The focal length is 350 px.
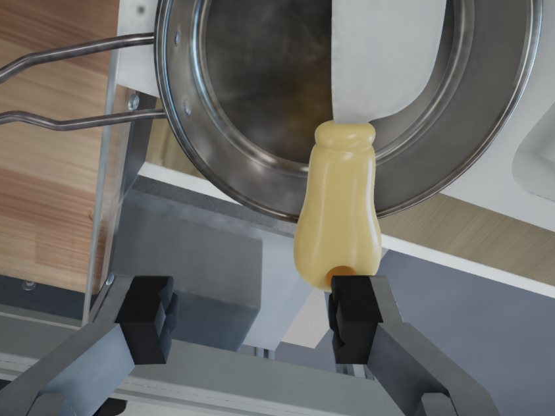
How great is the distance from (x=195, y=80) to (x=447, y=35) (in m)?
0.080

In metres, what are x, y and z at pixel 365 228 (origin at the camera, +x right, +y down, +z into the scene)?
(0.024, 0.005, 0.097)

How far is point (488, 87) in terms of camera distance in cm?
10.1

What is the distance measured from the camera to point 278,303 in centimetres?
71.5

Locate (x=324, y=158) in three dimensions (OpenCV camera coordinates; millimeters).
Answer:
(12, -12, 88)

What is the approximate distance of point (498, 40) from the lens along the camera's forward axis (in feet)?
0.312

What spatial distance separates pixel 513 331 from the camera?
109.5cm

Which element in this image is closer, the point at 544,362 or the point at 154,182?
the point at 154,182

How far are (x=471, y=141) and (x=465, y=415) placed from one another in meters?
0.072

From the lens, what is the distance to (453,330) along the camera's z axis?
1.089m

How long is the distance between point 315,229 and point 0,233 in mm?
176

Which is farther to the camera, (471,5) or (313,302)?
(313,302)

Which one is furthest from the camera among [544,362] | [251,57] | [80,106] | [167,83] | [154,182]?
[544,362]

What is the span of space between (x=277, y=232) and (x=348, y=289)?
0.518m

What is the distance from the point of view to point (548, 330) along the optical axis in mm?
1095

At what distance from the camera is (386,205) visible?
11.6 cm

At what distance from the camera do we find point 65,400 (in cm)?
6.9
